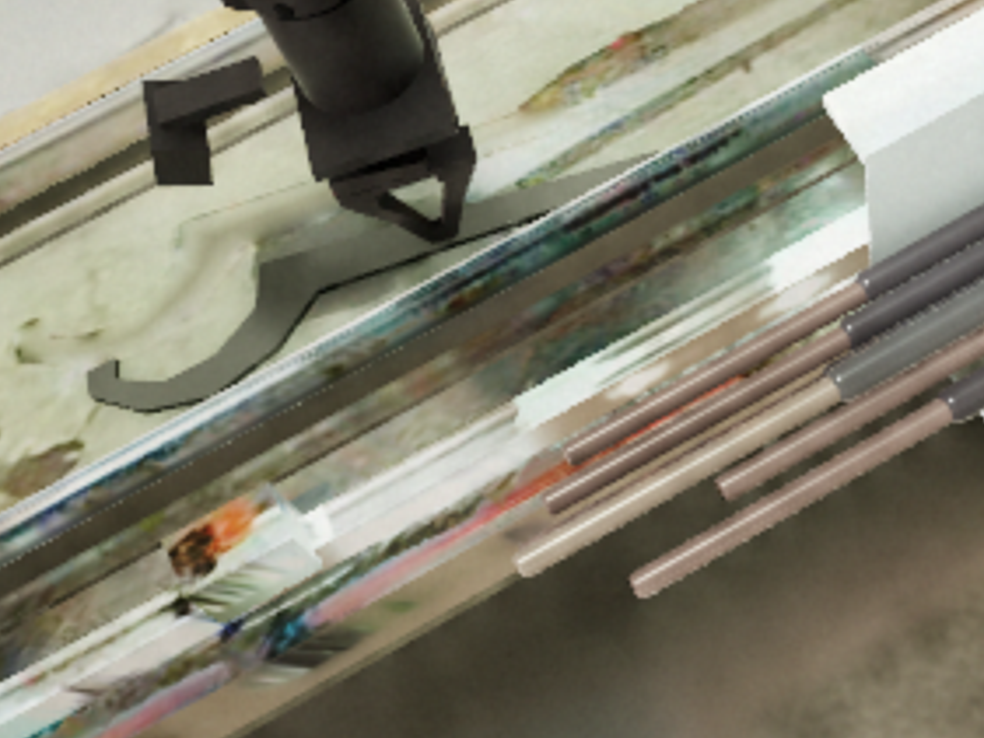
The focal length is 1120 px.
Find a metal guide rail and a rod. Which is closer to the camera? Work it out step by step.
Metal guide rail: at (264, 421), depth: about 53.9 cm
Rod: at (957, 403), depth: about 41.3 cm
Compare the depths: 41.3 < 53.9
Closer: rod
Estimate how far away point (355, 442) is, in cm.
56.7
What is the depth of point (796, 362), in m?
0.433
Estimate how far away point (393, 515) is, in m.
0.544
